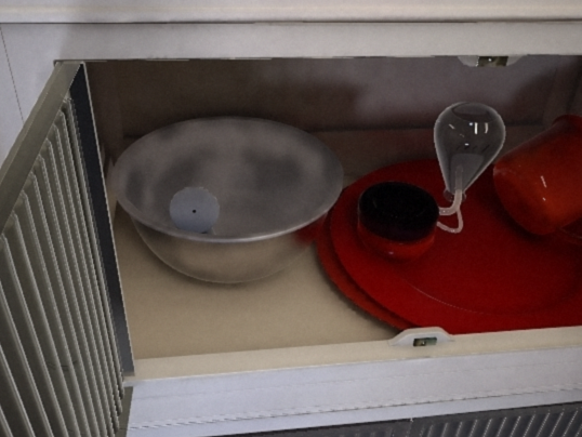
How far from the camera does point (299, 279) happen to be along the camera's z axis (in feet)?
1.702

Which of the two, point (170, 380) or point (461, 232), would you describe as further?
point (461, 232)

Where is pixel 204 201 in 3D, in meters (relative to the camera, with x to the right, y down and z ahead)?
(-0.062, -0.012, 0.459)

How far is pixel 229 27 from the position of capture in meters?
0.262

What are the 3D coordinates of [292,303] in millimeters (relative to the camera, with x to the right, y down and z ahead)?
(1, 67, 496)

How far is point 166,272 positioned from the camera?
520mm

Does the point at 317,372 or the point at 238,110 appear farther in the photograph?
the point at 238,110

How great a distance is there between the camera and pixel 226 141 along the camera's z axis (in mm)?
589

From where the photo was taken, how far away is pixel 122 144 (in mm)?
599

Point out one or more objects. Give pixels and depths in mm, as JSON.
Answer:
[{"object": "metal bowl", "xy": [298, 179], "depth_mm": 577}, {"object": "dark round lid", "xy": [387, 203], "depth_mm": 528}, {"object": "small grey disc", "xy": [199, 217], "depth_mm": 463}, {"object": "red mug", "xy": [568, 174], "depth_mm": 507}, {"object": "clear teardrop-shaped container", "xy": [457, 132], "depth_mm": 549}, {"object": "small red pot", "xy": [404, 251], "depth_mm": 508}]

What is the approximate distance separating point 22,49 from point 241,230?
32.6cm

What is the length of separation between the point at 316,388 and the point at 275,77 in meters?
0.295

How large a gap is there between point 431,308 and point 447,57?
0.250 meters

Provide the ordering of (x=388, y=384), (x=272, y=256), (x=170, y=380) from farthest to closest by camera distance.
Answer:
1. (x=272, y=256)
2. (x=388, y=384)
3. (x=170, y=380)

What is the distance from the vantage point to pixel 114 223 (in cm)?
57.0

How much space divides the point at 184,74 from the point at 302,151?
0.125 m

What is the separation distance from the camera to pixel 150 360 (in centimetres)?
39.5

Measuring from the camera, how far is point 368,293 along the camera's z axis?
1.576ft
